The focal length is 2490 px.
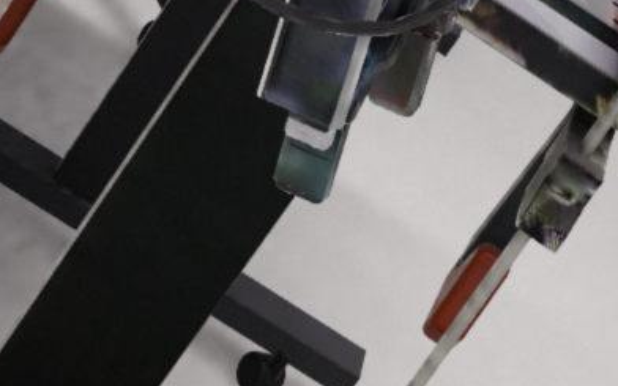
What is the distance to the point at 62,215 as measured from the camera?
228.8 cm

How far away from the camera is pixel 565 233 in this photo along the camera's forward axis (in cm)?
114.2

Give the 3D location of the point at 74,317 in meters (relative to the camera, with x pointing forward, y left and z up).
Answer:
(1.315, 0.123, -0.065)

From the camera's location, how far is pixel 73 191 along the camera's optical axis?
2.283 metres

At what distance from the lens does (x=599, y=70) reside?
1.151 meters

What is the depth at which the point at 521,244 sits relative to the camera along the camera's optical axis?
1.165 metres

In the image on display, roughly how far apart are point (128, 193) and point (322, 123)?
401 mm

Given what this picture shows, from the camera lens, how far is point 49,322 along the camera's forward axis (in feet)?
4.325

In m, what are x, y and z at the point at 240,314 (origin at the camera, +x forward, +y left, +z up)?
(2.305, 0.063, -0.112)

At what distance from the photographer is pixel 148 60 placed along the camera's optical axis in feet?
7.296

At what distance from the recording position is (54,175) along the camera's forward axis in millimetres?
2279

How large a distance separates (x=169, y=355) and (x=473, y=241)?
0.172m

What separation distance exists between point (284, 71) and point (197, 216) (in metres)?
0.397

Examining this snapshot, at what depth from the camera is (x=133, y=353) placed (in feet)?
4.329

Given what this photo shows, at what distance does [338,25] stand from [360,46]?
0.108ft

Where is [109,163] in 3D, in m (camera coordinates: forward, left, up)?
(2.267, 0.181, 0.027)
